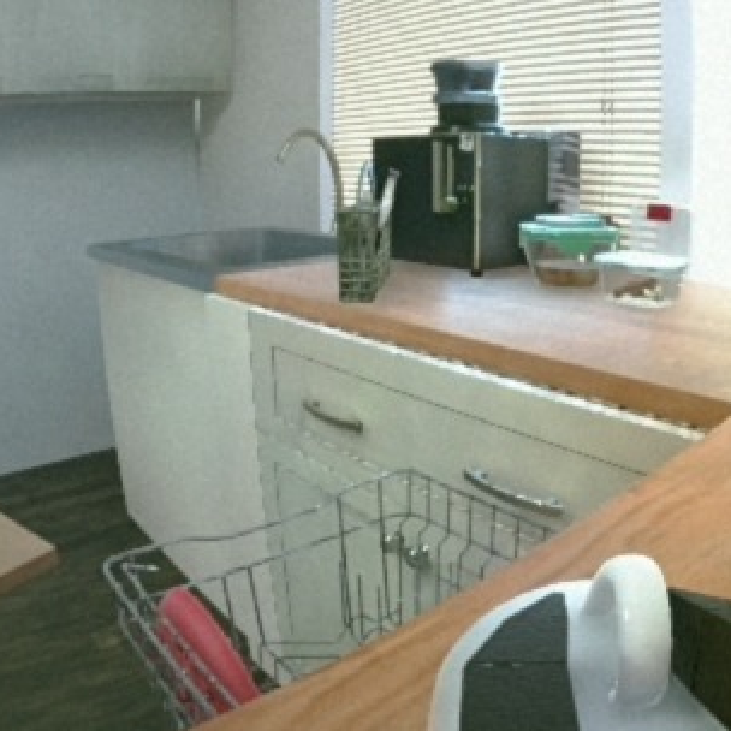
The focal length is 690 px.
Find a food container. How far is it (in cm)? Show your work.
Location: (640, 284)
Endpoints: (601, 280), (682, 280)
Apparent span = 682 - 601 = 81 px
Physical span ~ 12.5 cm
Depth = focal length * physical span / apparent span = 690 * 12.5 / 81 = 106.5 cm
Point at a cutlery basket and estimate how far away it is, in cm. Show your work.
Location: (345, 217)
Endpoints: (363, 163), (363, 302)
Apparent span = 302 - 163 = 139 px
Physical span ~ 21.7 cm
Depth = focal length * physical span / apparent span = 690 * 21.7 / 139 = 107.7 cm
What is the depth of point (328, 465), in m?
1.036
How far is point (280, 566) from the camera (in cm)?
122.5
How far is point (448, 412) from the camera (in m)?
0.827
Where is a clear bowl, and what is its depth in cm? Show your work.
Location: (571, 265)
Endpoints: (569, 216), (569, 290)
Apparent span = 290 - 216 = 74 px
Physical span ~ 12.1 cm
Depth = focal length * physical span / apparent span = 690 * 12.1 / 74 = 112.8 cm
